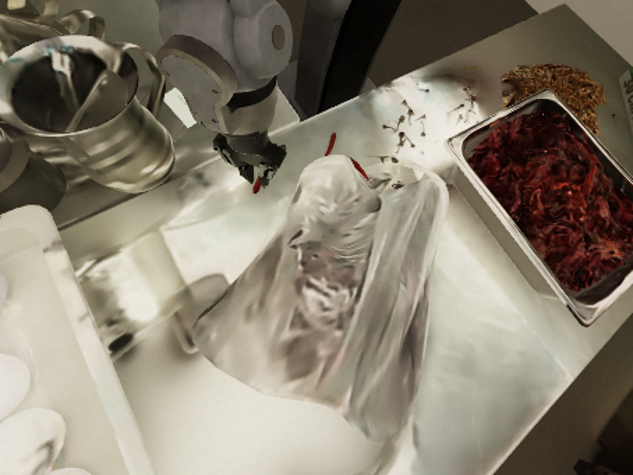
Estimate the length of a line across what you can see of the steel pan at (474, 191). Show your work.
Real size ≈ 33.4 cm
Edge pixels: (480, 121), (630, 285)
Size in pixels = √((630 − 480)² + (285 − 121)²) = 222 px
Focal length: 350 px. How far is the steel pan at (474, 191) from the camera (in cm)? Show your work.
Distance = focal length × real size ÷ size in pixels = 350 × 33.4 ÷ 222 = 52.7 cm
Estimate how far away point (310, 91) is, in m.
1.082
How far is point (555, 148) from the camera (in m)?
0.564
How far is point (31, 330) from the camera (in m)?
0.439
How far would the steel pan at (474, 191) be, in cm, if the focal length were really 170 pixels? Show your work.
Distance = focal length × real size ÷ size in pixels = 170 × 33.4 ÷ 222 = 25.6 cm
